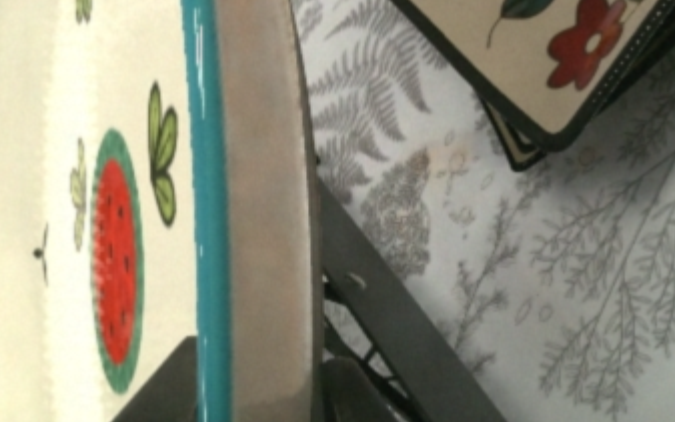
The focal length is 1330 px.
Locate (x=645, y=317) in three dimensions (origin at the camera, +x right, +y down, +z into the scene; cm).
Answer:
(10.9, 3.7, 47.0)

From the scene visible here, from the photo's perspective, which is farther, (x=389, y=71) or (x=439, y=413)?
(x=389, y=71)

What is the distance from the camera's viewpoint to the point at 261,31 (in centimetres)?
11.9

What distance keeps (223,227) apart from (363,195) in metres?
0.503

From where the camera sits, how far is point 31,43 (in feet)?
0.889

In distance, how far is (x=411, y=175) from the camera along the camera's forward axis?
1.939 ft

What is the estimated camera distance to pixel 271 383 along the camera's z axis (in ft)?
0.382

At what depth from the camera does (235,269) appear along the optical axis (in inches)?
4.37

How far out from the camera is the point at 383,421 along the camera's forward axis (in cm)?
12.2

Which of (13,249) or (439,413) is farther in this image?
(439,413)

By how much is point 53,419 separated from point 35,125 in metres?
0.061

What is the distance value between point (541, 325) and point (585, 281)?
25 millimetres

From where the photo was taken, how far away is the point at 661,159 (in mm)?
485

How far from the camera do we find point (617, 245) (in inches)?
19.26

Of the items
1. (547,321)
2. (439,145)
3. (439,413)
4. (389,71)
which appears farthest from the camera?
(389,71)

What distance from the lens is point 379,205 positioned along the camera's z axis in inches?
23.71

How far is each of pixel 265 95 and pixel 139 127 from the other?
3.06 inches

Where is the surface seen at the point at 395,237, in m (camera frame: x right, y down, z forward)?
(0.026, 0.011, 0.587)

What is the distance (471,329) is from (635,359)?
84 millimetres

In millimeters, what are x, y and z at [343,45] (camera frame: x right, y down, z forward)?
(3, -83, 660)

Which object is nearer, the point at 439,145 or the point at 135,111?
the point at 135,111

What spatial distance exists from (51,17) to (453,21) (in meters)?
0.291

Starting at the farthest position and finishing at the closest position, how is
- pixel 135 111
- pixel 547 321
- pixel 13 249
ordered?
pixel 547 321, pixel 13 249, pixel 135 111
